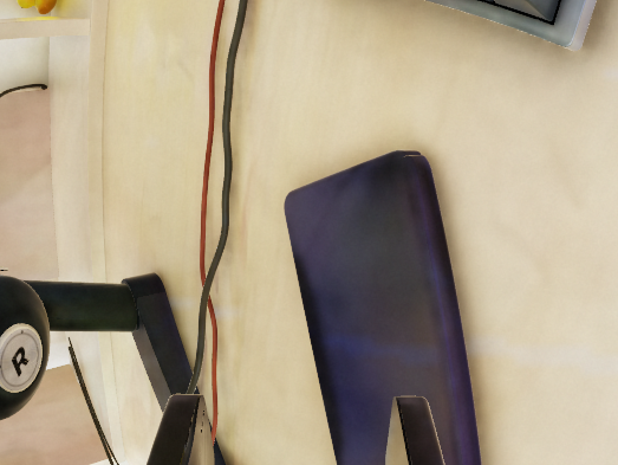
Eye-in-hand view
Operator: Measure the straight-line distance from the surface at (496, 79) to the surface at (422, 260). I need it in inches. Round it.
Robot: 3 in
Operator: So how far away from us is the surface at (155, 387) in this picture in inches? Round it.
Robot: 16 in
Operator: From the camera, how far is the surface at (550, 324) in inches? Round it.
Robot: 6 in
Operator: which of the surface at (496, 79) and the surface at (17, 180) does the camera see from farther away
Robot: the surface at (17, 180)
